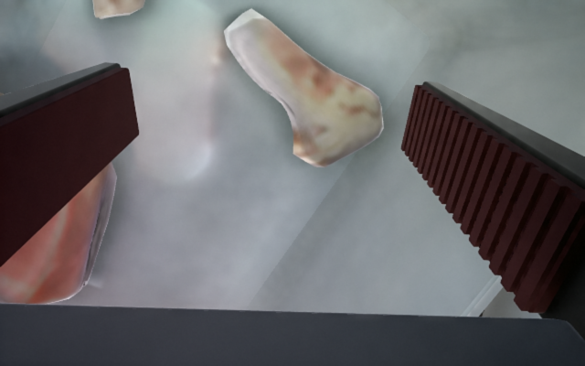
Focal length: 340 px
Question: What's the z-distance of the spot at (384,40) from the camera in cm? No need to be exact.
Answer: 18 centimetres

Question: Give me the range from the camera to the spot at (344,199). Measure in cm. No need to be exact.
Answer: 21 centimetres

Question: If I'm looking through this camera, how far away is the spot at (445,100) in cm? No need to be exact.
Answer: 9 centimetres

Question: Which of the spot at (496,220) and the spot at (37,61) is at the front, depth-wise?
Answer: the spot at (496,220)

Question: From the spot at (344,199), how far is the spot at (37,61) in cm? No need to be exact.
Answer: 17 centimetres

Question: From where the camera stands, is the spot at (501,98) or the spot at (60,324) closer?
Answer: the spot at (60,324)

